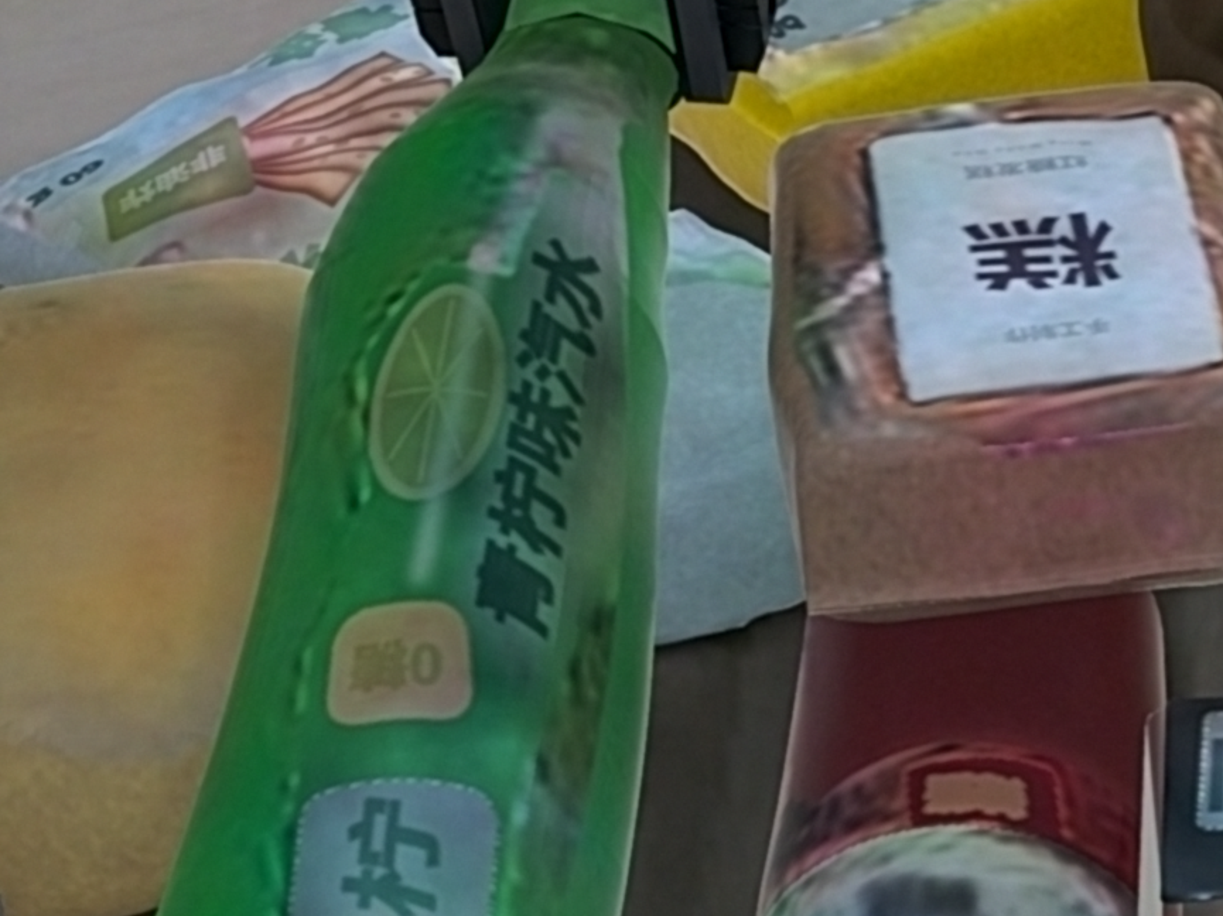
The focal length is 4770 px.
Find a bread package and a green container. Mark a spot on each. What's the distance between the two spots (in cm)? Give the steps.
Bread package: pixel (1085, 257), depth ≈ 70.8 cm
Green container: pixel (382, 829), depth ≈ 64.5 cm
Offset across the image ≈ 12.3 cm
Depth offset = 70.8 - 64.5 = 6.3 cm
Straight-line distance = √(offset across the image² + depth offset²) = √(12.3² + 6.3²) = 13.8 cm
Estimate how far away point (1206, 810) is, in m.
0.631
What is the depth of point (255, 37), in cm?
94.7
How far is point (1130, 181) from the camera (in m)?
0.725
